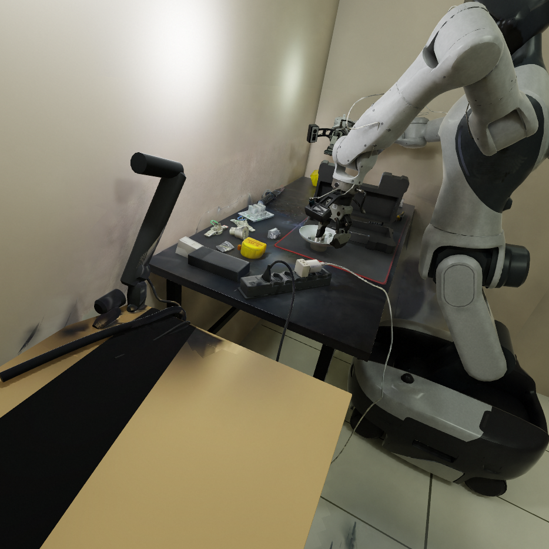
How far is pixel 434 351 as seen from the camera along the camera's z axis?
1593 millimetres

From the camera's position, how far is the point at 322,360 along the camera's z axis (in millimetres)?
861

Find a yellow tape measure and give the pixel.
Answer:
(253, 245)

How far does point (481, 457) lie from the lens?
1.204 m

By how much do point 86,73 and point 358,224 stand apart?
978mm

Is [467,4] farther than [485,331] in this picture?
No

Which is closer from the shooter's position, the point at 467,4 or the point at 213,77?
the point at 467,4

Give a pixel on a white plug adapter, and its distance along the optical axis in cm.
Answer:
(313, 266), 88.0 cm

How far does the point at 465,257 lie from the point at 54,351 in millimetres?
1163

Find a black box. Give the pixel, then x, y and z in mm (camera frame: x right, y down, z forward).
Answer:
(224, 264), at (-129, -26, 896)

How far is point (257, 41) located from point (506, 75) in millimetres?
691

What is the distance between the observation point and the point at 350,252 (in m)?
1.142

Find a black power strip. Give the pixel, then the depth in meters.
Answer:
(280, 283), 0.852 meters

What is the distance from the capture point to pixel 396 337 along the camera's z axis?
164.6cm

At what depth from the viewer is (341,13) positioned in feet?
5.080

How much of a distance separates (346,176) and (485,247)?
538 millimetres

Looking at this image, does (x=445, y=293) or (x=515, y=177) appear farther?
(x=445, y=293)

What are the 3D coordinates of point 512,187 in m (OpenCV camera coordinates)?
(0.699, -0.257, 1.036)

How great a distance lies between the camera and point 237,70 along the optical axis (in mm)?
1005

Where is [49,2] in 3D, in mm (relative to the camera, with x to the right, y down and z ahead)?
(-332, -400, 512)

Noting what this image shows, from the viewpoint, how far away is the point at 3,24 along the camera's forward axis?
18.53 inches
